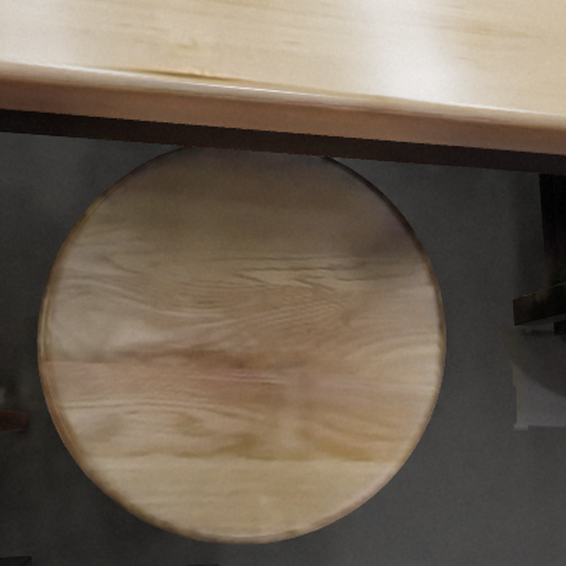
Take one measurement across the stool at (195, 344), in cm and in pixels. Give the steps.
Actual size ≈ 32.9 cm
Opposite edges: (37, 332), (444, 363)
Size in the image = √((444 − 37)² + (363 − 332)²) = 408 px
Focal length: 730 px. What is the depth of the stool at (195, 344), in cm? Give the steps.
Depth = focal length × actual size / size in the image = 730 × 32.9 / 408 = 58.9 cm
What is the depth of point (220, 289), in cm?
59.9
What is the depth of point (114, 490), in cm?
54.7
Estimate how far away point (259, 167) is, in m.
0.631
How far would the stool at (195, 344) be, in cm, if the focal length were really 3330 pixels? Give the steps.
Depth = focal length × actual size / size in the image = 3330 × 32.9 / 408 = 268.5 cm
